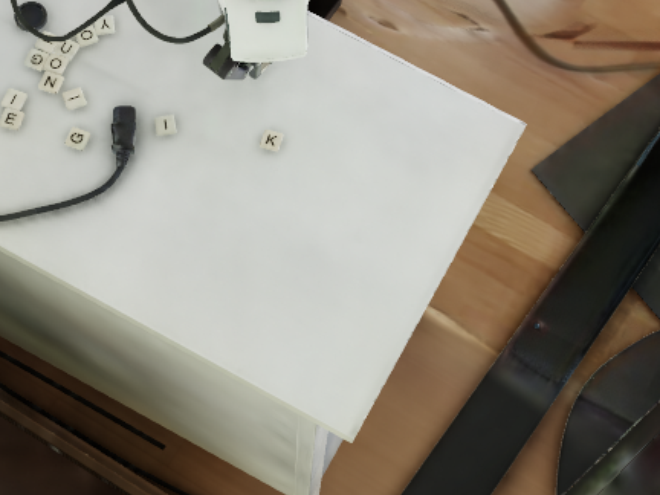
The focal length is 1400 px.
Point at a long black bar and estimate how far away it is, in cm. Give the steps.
Location: (562, 304)
Endpoints: (547, 287), (603, 327)
Apparent size = √((603 - 547)² + (327 - 287)²) = 69 px
Actual size ≈ 9.5 cm
Distance from the camera = focal length × actual size / apparent size = 1400 × 9.5 / 69 = 192.8 cm
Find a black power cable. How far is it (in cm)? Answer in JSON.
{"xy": [124, 115], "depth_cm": 133.8}
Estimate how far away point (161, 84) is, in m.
1.38
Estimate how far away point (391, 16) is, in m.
2.15
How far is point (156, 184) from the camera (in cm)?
133.1
